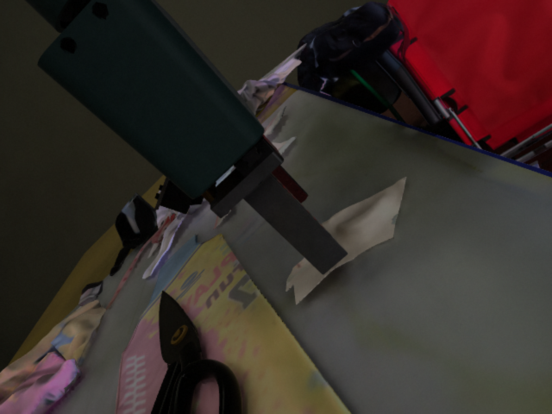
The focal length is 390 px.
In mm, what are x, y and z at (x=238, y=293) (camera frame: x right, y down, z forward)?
(-30, 68, 310)

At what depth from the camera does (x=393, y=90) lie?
49.34 inches

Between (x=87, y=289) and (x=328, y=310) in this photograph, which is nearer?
(x=328, y=310)

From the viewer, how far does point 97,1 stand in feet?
0.428

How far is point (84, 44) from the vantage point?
13.4 cm

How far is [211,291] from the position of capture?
0.354m

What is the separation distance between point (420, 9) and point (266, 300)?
3.961ft

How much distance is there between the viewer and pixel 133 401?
0.311 meters

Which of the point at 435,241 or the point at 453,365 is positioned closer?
the point at 453,365

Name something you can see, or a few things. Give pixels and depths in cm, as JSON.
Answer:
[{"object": "black scissors", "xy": [182, 386], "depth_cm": 24.6}, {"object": "long pink strip", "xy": [166, 222], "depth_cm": 65.3}]

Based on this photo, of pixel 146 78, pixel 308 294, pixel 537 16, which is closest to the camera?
pixel 146 78

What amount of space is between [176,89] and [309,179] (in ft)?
0.815

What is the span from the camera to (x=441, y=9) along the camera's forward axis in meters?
1.170

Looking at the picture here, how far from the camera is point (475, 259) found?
0.578 ft

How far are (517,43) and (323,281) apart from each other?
1.193 meters

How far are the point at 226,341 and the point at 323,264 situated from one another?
4.20 inches

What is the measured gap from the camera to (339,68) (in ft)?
3.783

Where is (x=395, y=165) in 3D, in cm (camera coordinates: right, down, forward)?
(8.6, -3.0, 28.4)
